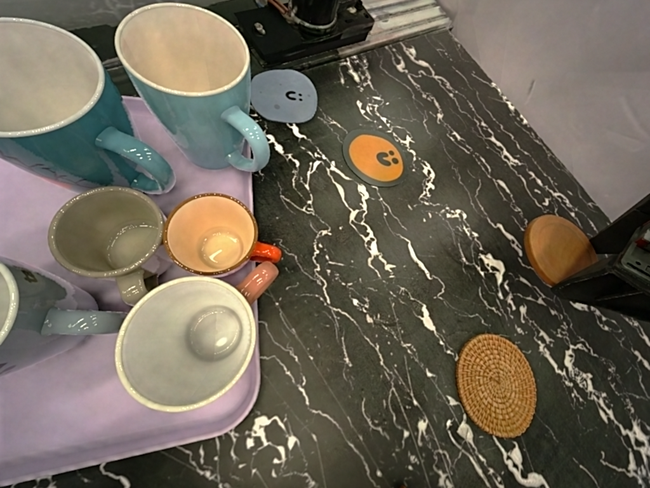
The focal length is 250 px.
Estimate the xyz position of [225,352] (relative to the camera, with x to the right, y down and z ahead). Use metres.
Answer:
(-0.084, 0.091, 0.207)

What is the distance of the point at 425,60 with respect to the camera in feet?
1.327

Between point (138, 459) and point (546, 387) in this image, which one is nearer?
point (138, 459)

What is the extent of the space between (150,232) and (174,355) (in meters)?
0.110

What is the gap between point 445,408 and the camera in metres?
0.249

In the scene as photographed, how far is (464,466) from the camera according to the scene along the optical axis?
0.780 feet

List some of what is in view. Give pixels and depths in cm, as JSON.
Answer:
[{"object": "pink cup", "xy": [190, 366], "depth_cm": 18.2}, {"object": "light blue cup", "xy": [188, 102], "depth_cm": 16.3}, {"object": "yellow orange smiley coaster", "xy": [375, 167], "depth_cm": 31.2}, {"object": "small grey cup", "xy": [76, 240], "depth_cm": 17.9}, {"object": "woven coaster", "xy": [496, 374], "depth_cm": 26.6}, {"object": "blue smiley coaster", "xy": [286, 97], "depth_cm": 30.9}]

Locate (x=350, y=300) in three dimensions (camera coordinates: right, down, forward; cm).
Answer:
(2.7, 5.9, 25.7)

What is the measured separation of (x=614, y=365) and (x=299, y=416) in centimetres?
40.8

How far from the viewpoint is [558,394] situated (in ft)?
0.936

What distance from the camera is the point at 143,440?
0.180 meters

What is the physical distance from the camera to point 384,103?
0.353 metres

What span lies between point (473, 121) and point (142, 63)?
1.403 ft

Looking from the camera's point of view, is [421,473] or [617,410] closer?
[421,473]

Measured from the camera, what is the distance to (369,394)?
235mm

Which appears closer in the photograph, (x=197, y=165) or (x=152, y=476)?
(x=152, y=476)

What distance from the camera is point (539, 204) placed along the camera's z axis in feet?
1.217

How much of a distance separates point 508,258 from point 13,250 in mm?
507
